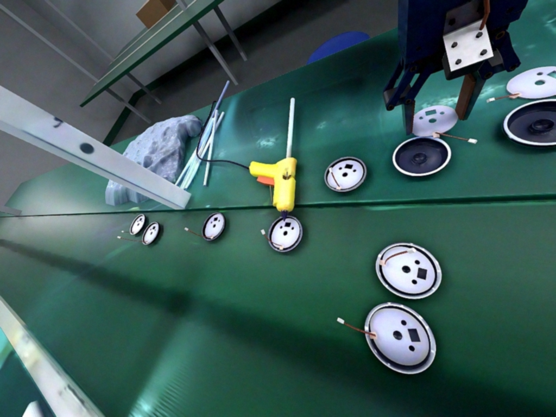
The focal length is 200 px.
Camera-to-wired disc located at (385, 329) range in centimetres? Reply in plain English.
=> It's roughly 22.7 cm from the lens.
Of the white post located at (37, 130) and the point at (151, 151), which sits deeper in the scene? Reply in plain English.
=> That would be the point at (151, 151).
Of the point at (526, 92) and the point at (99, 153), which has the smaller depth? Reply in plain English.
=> The point at (526, 92) is closest.
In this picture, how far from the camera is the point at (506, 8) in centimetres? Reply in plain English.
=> It's about 15.7 cm away.
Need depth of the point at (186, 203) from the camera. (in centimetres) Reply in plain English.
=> The camera is 50.8 cm from the point at (186, 203).
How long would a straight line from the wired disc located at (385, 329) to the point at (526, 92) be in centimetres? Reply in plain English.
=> Somewhere around 35.1 cm.
